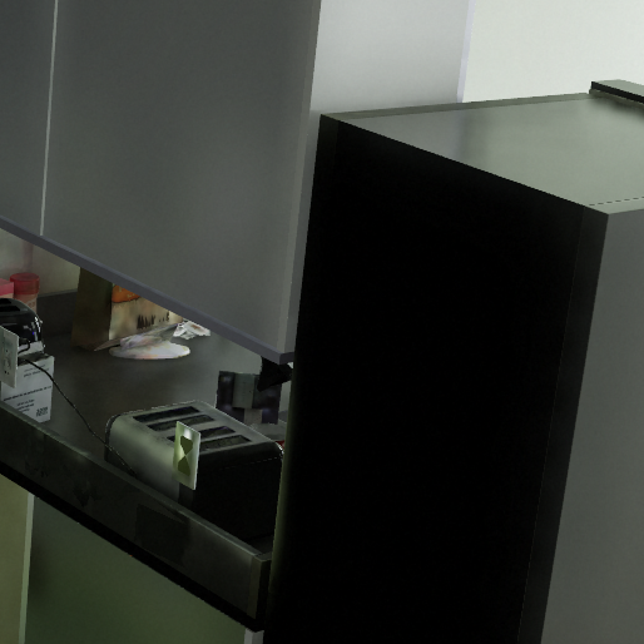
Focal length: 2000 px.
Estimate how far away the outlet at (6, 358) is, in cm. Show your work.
Physical size ≈ 10.6 cm
Opposite edges: (5, 383), (8, 331)
Size in pixels = √((8 − 5)² + (383 − 331)²) = 52 px
Distance = focal length × physical size / size in pixels = 2000 × 10.6 / 52 = 407.7 cm
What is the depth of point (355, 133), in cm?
310.1
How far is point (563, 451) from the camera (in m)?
2.888
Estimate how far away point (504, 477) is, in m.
2.979
